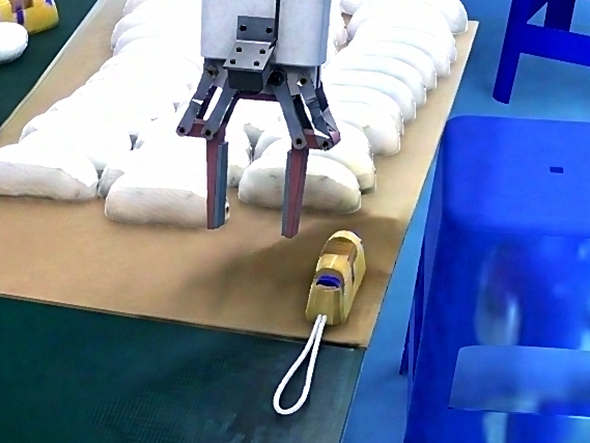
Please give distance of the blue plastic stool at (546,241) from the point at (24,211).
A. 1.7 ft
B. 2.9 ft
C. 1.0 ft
B
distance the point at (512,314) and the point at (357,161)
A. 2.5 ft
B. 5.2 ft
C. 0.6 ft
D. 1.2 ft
A
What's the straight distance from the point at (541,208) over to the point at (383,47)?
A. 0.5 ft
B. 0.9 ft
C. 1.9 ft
C
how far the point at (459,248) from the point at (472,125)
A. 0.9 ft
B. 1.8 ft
A
